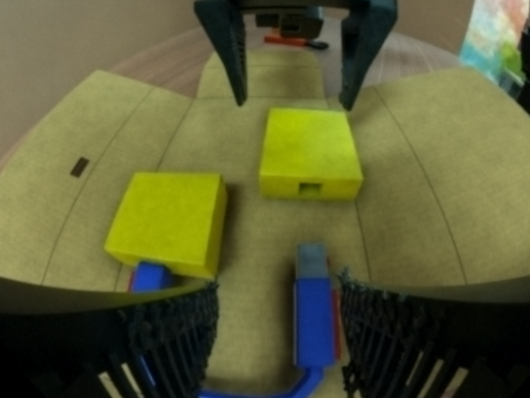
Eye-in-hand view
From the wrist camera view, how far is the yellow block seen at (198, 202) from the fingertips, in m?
0.071 metres.
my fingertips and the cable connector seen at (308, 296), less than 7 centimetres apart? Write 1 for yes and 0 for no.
1
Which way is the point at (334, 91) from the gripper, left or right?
Right.
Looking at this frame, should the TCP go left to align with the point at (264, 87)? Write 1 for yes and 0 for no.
1
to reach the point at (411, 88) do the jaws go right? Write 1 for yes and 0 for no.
1
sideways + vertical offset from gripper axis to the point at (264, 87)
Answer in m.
Left 0.015 metres; up 0.139 metres.
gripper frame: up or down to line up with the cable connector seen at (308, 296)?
Down.
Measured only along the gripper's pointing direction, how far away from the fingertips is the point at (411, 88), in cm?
12.3 centimetres.
